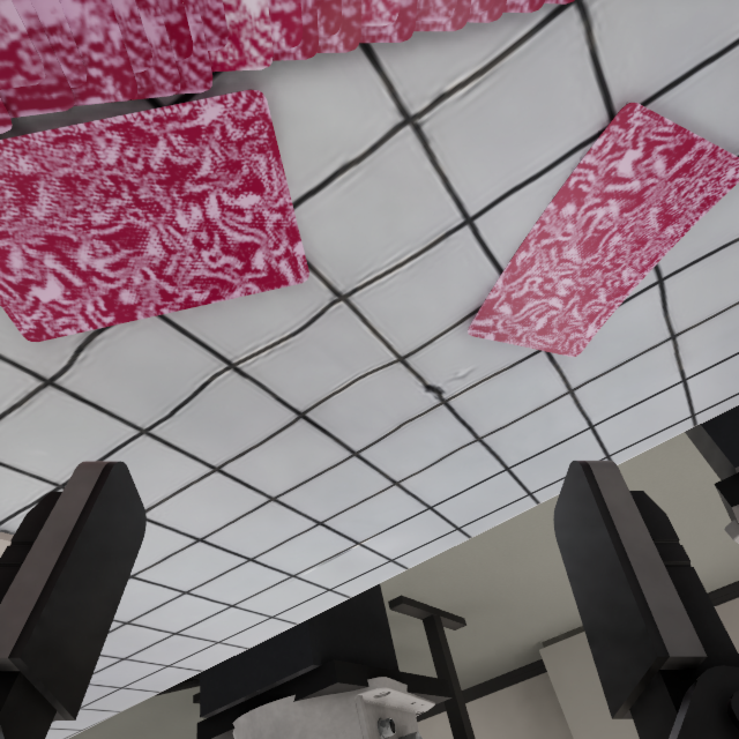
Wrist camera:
* **the pink patterned rectangle at pixel <126, 178>–the spot at pixel <215, 233> distance:** 2.6 centimetres
* **the spot at pixel <45, 610> to the spot at pixel <29, 634> straight line:** 0.4 centimetres
* **Euclidean the spot at pixel <263, 486>–the spot at pixel <129, 183>:** 15.3 centimetres
* **the pink patterned rectangle at pixel <126, 178> depth:** 13.7 centimetres
* **depth at the spot at pixel <45, 610>:** 7.8 centimetres
